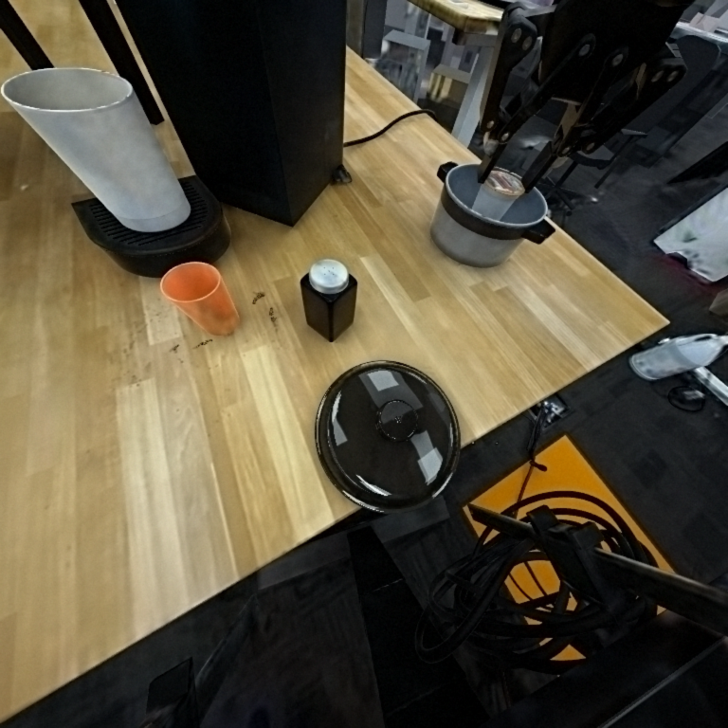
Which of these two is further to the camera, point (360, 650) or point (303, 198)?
point (360, 650)

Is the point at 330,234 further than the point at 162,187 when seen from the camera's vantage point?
Yes

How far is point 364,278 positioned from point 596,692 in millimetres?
312

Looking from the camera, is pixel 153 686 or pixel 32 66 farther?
pixel 32 66

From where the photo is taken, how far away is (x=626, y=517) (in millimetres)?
889

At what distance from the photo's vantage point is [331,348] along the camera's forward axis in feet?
0.728

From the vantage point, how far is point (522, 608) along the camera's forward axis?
166mm

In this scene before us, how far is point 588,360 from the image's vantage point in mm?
253

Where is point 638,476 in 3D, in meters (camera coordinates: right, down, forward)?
(1.173, 0.480, 0.966)

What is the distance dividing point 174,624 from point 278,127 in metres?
1.123

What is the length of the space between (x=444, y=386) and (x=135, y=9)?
38.4cm

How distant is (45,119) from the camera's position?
0.475 ft

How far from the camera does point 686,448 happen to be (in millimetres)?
1049

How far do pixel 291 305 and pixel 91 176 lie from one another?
6.68 inches

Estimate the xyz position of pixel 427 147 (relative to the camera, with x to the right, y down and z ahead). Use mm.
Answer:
(122, -413, 431)

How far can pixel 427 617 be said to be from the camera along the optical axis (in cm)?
21.7

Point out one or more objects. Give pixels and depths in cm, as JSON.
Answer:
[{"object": "black pot lid", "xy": [389, 443], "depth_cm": 17.2}, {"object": "grey pot", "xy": [461, 229], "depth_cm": 26.5}, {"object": "white mug", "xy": [75, 114], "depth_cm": 14.5}, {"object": "small orange cup", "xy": [187, 287], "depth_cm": 19.0}]

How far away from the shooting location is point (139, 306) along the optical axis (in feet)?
0.711
